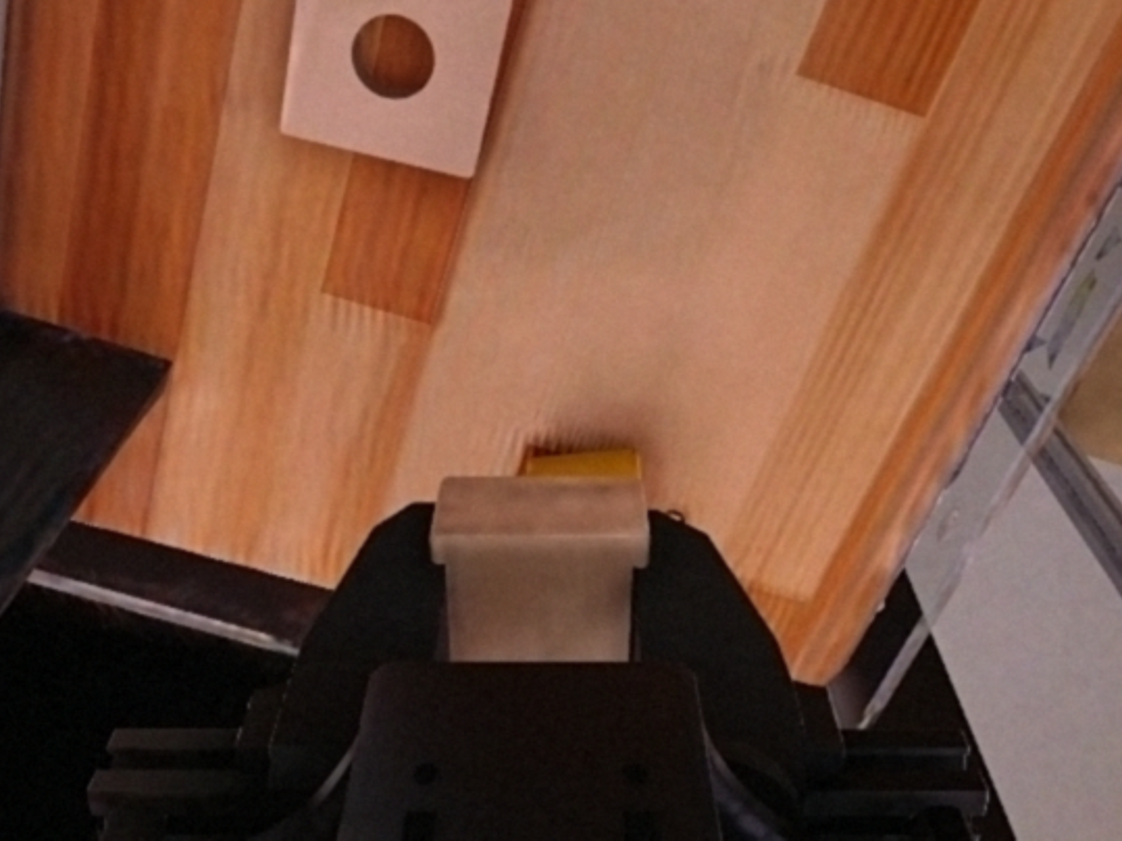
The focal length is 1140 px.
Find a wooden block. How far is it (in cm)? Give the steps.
Pixel: (357, 119)
Endpoints: (291, 27), (497, 73)
Size in the image = √((497 − 291)² + (73 − 27)²) = 211 px
Physical size ≈ 4.4 cm
Distance from the camera = focal length × physical size / size in the image = 1140 × 4.4 / 211 = 23.8 cm
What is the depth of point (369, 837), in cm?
8.3
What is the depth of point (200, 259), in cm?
27.7
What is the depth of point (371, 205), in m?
0.27
